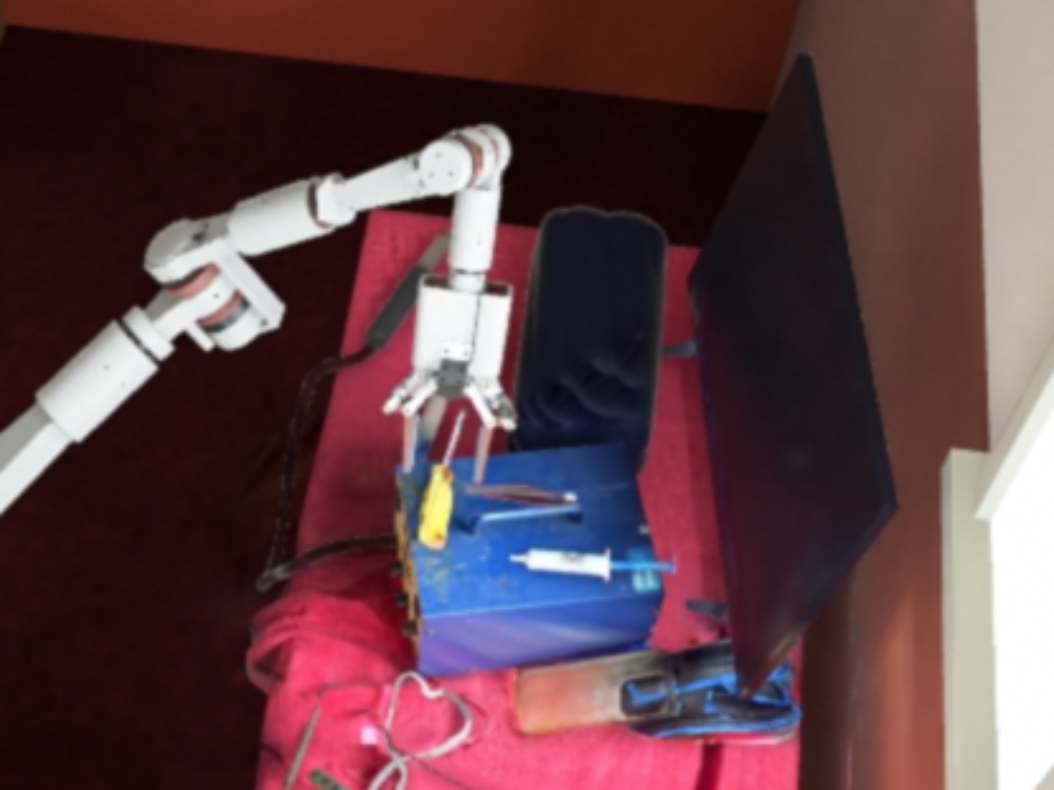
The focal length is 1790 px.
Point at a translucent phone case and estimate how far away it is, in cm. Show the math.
Pixel: (595, 684)
Edges: (516, 705), (675, 680)
Size in the image = √((675 − 516)² + (705 − 680)²) = 161 px
Physical size ≈ 16.5 cm
Distance = focal length × physical size ÷ size in the image = 1790 × 16.5 ÷ 161 = 183.4 cm
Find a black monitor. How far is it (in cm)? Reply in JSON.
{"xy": [755, 288], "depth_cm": 185.7}
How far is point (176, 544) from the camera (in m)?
2.884
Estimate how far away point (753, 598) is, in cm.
177.6
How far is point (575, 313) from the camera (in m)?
2.013
